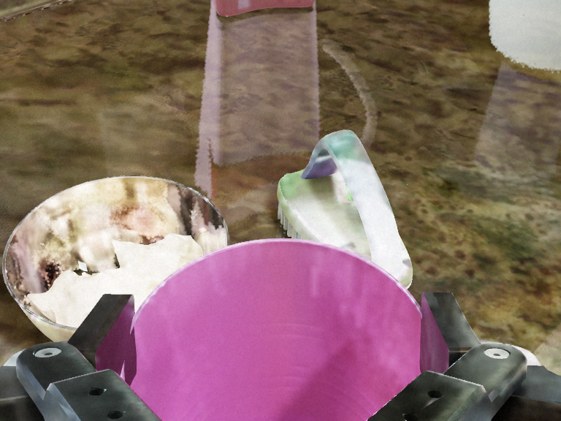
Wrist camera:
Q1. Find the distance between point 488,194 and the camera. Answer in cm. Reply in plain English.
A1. Along the camera's viewing axis, point 488,194 is 55.5 cm out.

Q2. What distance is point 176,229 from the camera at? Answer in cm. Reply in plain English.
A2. From the viewpoint of this photo, point 176,229 is 48.0 cm away.

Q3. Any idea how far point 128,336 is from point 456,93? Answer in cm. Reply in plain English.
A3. As the crow flies, point 128,336 to point 456,93 is 52.0 cm.

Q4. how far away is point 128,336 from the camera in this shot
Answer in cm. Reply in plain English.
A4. The depth of point 128,336 is 18.8 cm.

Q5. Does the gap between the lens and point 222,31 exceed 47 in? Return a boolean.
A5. False

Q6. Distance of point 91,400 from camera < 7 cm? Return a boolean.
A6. False

